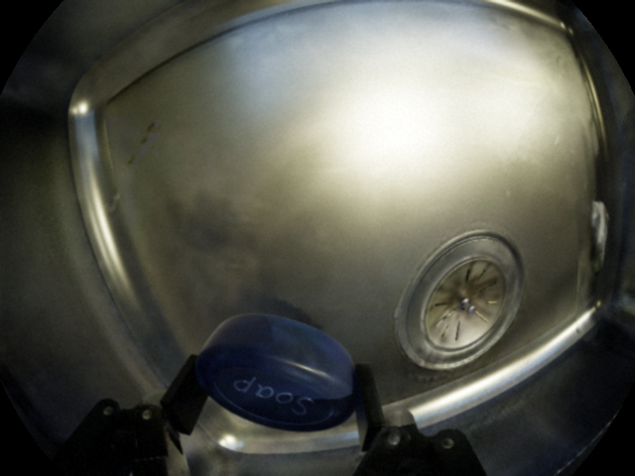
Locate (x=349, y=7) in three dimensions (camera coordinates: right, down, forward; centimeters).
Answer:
(2.1, -15.1, 10.4)

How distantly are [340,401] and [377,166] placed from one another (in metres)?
0.123

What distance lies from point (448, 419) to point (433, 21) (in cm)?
33.0

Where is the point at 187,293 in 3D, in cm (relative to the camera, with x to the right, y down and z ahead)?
(-9.3, 3.9, 15.1)

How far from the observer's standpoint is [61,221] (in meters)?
0.097

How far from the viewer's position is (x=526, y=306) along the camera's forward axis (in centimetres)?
15.6

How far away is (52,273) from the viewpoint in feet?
0.274

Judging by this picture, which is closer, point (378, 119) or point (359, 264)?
point (378, 119)

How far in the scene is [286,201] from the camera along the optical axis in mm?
137

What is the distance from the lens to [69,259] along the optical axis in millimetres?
101

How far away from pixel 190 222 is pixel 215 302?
2.27 inches

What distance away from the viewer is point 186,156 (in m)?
0.129

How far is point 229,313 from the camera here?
15.5 centimetres

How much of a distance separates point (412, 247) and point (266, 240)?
3.60 inches

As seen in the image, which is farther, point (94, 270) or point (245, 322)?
point (94, 270)

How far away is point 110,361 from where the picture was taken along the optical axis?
4.32 inches

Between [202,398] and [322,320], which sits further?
[322,320]

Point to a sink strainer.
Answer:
[458, 291]
